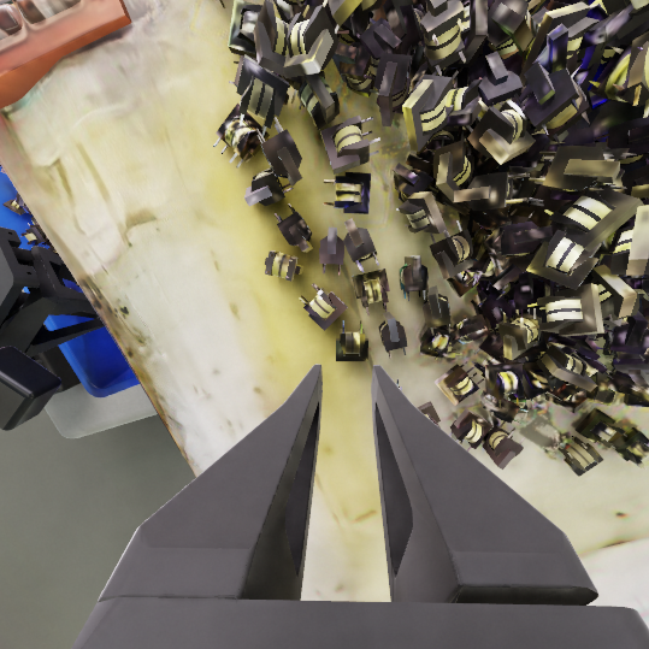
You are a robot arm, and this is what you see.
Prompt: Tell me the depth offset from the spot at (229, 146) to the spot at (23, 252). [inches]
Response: 5.3

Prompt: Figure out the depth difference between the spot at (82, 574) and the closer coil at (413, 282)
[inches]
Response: 43.8

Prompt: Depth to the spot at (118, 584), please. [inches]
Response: 1.5

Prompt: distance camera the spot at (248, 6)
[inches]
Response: 3.8

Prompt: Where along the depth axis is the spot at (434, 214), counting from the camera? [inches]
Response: 3.7

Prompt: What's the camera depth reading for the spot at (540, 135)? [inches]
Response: 3.2

